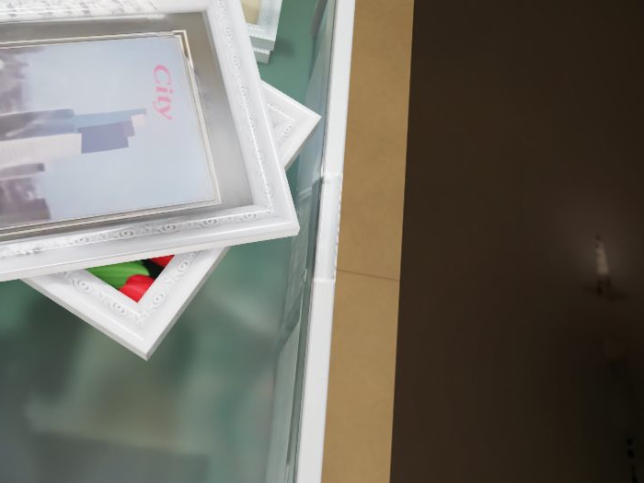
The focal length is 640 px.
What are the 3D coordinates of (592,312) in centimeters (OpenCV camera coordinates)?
(77.5, 20.3, 182.7)

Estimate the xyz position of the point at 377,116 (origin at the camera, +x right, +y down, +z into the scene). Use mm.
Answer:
(170, -382, 1954)

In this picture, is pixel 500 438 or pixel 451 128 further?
pixel 451 128

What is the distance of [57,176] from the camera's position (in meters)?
0.481

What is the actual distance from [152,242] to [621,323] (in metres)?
1.700

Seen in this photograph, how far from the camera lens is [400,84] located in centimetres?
202.5

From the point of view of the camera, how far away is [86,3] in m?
0.537

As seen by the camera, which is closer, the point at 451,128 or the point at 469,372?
the point at 469,372

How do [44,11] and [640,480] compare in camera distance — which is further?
[640,480]

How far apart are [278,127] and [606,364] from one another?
1.533m

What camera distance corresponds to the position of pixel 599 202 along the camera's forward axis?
6.550 ft

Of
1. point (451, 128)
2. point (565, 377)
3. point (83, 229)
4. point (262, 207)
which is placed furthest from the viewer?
point (451, 128)

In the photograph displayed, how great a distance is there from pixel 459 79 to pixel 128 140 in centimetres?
174.8

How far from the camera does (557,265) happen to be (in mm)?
1868

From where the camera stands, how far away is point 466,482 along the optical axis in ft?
5.091

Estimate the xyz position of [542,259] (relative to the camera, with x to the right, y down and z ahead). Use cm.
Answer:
(64.3, 5.4, 186.5)

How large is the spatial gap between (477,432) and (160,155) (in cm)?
133.9

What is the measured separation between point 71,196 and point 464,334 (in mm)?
1392

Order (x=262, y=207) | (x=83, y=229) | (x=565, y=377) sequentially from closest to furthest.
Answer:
1. (x=83, y=229)
2. (x=262, y=207)
3. (x=565, y=377)

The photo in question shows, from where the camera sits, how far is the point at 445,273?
5.835 feet

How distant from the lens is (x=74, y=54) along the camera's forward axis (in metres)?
0.525

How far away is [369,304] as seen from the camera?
1.691m

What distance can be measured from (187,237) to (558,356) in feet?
4.961
